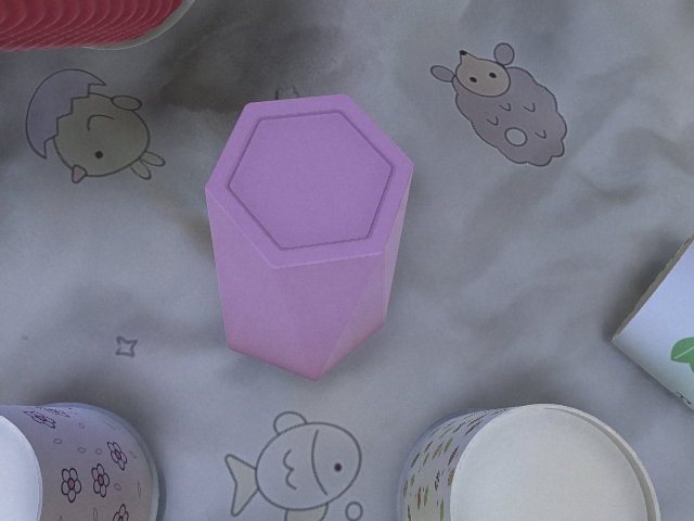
In the real world, how wide is the pink faceted plastic cup located at <280, 257>? No need to be exact. Reply in plain English.
=> The breadth of the pink faceted plastic cup located at <280, 257> is about 0.05 meters.
